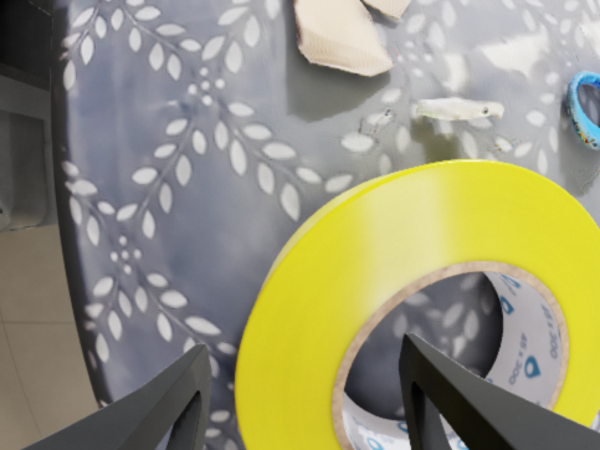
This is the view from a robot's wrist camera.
Q1. What's the 3D distance the yellow packing tape roll @ [519, 256] to the small white strip @ [451, 113]? Reply in plain English.
A1. It's about 2.4 inches.

Q2. Is it the case that the yellow packing tape roll @ [519, 256] is closer to the camera than the torn cardboard scrap @ [328, 32]?
A2. Yes

Q3. For this image, is the camera closer to the surface at [583, 441] or not, when compared with the small white strip @ [451, 113]?
A3. Yes

Q4. For this image, determine the depth of the surface at [384, 387]. Reply in plain English.
A4. 5.8 inches or so.

Q5. closer one? the surface at [512, 198] / the surface at [593, 188]
Reply in plain English.
A5. Pretty sure it's the surface at [512, 198].

Q6. Less than 2.5 inches between the lens and the surface at [134, 131]?
A6. No

Q7. what is distance of the surface at [133, 49] to the camera
Reply in plain English.
A7. That's 5.4 inches.

